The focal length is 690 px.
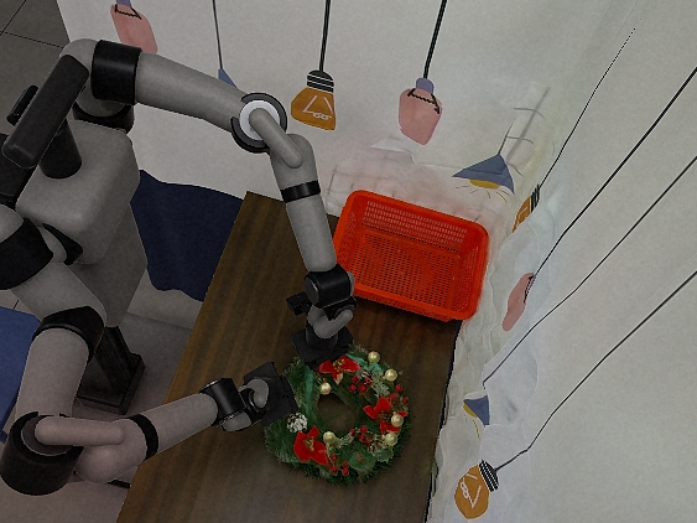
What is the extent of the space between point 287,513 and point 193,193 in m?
0.843

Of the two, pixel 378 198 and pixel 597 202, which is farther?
pixel 378 198

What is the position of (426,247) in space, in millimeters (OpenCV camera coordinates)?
(187, -34, 1643)

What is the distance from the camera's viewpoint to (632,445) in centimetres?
55.2

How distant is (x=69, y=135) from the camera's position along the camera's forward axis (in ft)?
3.246

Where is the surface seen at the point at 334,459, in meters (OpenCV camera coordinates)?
(-0.025, 0.375, 1.299)

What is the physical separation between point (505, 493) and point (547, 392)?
0.208m

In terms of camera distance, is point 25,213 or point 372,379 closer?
point 25,213

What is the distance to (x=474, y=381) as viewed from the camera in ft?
4.349

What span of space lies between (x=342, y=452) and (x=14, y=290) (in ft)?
2.142

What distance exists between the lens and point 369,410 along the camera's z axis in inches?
53.71

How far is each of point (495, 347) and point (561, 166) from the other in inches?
13.04

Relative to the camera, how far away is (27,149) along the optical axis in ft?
2.929

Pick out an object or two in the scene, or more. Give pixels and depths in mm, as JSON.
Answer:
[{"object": "red flower", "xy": [308, 448], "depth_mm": 1314}, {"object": "green wreath", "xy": [365, 460], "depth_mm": 1326}, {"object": "red plastic basket", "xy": [472, 242], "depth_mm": 1601}]

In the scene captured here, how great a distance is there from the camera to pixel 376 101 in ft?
4.292

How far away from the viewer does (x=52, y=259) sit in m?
1.016

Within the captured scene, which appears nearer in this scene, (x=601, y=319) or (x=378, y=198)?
(x=601, y=319)

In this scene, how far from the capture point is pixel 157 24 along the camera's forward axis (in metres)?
1.300
